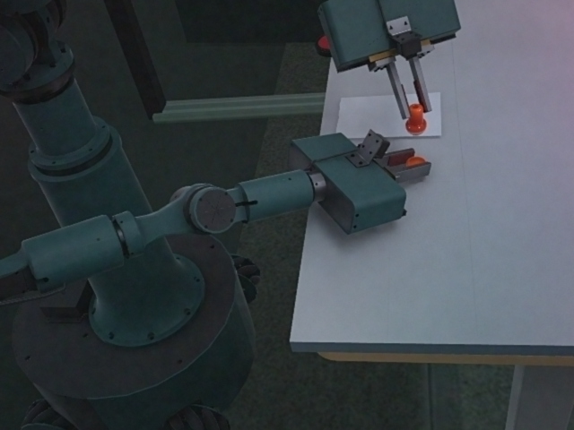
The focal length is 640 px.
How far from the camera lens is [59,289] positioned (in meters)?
0.661

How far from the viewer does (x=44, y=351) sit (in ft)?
4.311

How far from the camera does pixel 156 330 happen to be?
1.283 m

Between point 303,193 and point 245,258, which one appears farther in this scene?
point 245,258

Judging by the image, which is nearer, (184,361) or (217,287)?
(184,361)

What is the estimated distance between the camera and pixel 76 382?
1.248 metres

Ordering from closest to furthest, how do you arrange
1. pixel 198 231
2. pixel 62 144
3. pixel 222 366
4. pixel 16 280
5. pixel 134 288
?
1. pixel 16 280
2. pixel 198 231
3. pixel 62 144
4. pixel 134 288
5. pixel 222 366

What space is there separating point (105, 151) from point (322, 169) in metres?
0.459

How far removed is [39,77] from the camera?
3.054 feet

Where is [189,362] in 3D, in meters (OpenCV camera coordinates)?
(-0.187, 0.284, 1.239)

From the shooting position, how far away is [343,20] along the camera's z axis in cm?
74.2

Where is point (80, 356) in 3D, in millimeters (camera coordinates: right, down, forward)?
(-415, 283, 1291)

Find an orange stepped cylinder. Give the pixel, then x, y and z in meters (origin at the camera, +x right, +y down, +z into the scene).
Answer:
(416, 121), at (0.157, -0.113, 0.779)

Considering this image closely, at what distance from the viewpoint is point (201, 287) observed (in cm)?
135.8

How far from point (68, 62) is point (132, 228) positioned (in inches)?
15.76

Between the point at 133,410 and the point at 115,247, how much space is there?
676mm

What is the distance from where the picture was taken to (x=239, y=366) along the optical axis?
4.557 feet

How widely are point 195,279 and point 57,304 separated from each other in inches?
11.44
